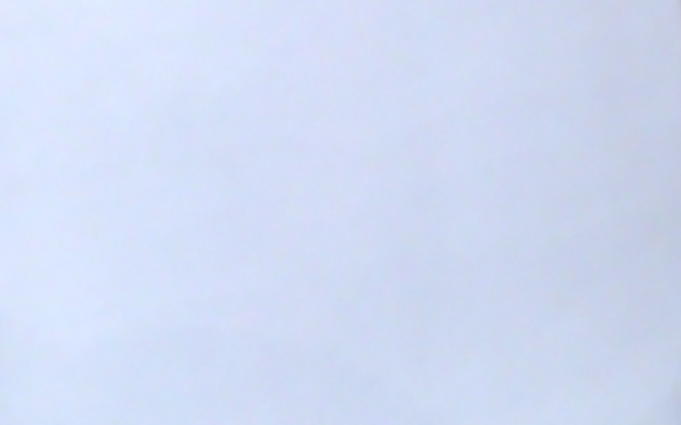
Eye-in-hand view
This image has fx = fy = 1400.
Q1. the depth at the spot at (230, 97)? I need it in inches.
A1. 4.0 in.

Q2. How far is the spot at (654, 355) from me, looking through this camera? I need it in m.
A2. 0.102 m from the camera.

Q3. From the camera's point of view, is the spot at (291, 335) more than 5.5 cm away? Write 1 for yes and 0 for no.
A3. 1

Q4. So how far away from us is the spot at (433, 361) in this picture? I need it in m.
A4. That's 0.104 m.

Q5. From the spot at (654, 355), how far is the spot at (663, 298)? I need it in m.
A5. Roughly 0.004 m in a straight line.

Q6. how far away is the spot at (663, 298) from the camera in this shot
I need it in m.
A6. Close to 0.101 m.

